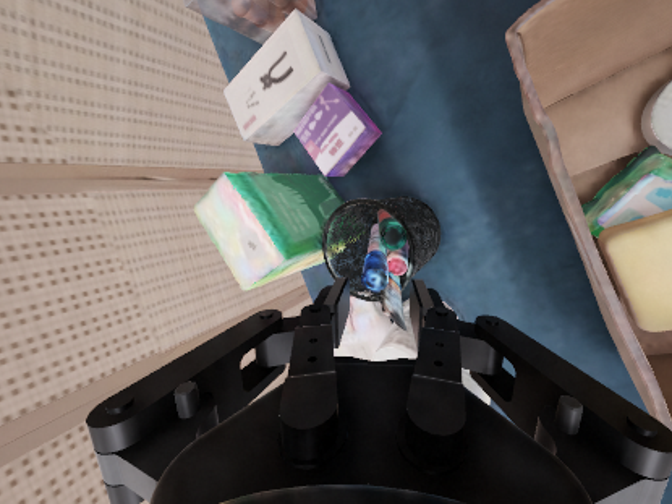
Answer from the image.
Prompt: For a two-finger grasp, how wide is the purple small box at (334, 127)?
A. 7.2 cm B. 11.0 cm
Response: A. 7.2 cm

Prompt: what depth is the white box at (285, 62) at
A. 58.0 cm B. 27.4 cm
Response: B. 27.4 cm

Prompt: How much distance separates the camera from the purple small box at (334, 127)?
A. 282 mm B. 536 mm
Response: A. 282 mm

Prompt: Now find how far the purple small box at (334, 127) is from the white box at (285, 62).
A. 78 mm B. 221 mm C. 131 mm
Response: A. 78 mm

